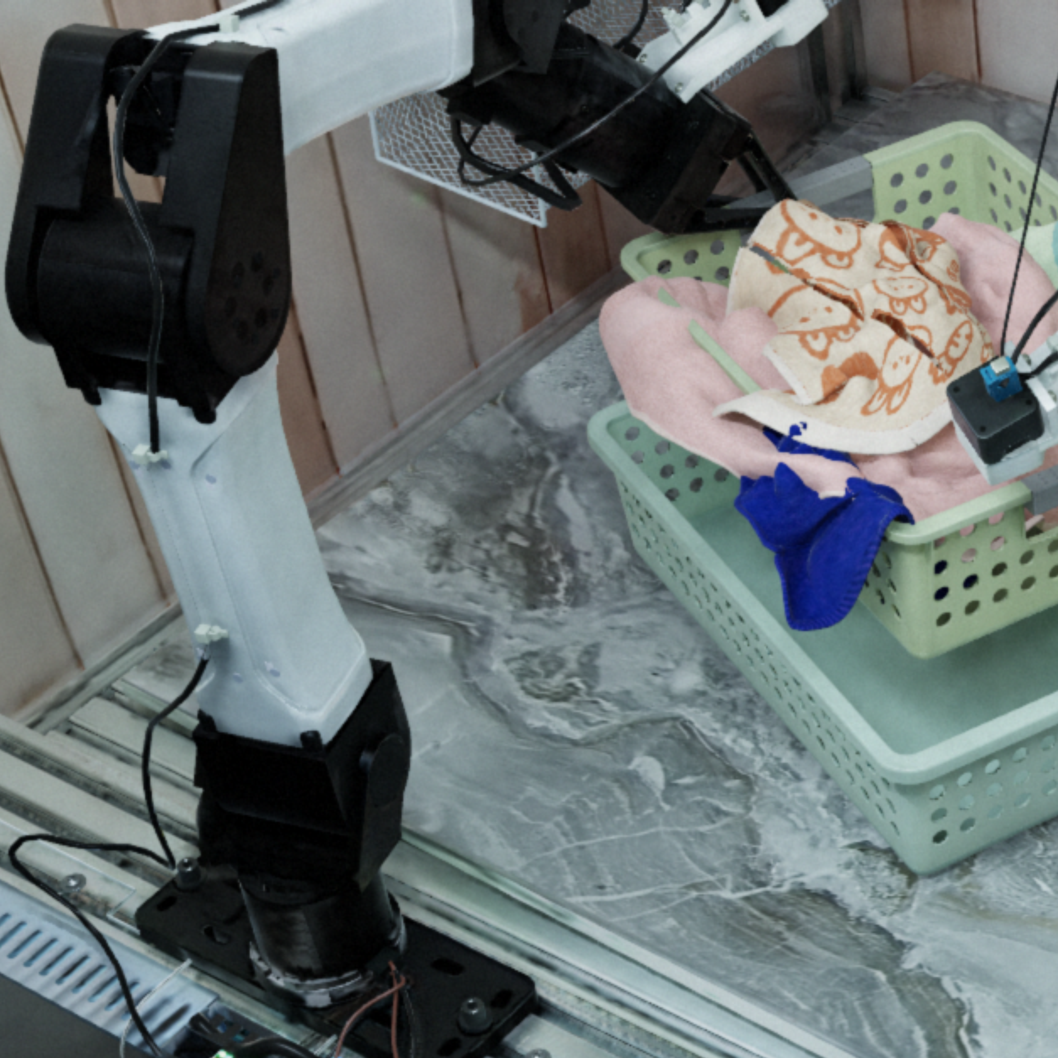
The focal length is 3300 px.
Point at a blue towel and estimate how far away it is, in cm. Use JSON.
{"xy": [812, 561], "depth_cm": 147.2}
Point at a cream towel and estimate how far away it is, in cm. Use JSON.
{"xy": [854, 297], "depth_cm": 152.2}
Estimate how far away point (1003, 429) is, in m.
1.355
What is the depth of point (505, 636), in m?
1.703
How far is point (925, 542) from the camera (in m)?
1.430
